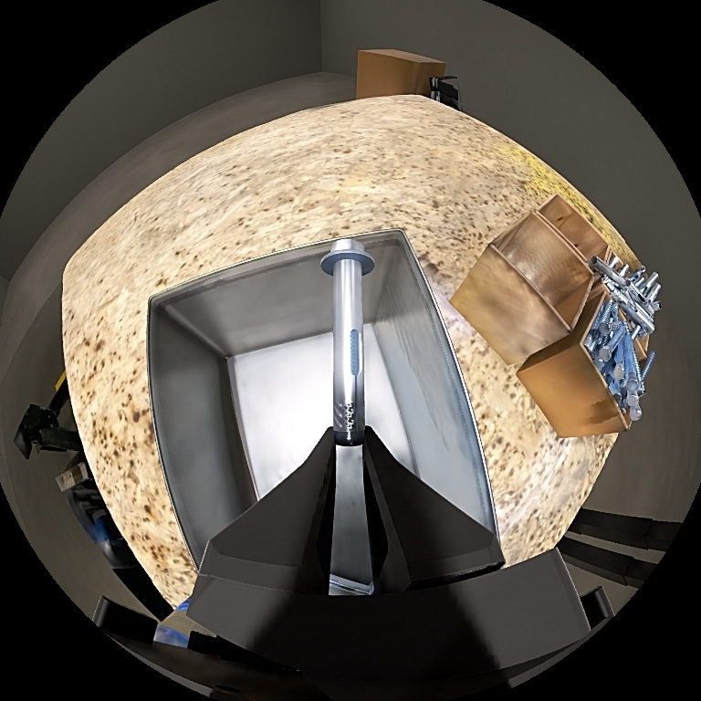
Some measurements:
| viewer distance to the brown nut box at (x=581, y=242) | 250 millimeters. |
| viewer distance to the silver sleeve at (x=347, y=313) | 100 millimeters. |
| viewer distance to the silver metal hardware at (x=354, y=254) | 100 millimeters. |
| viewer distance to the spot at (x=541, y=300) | 176 millimeters. |
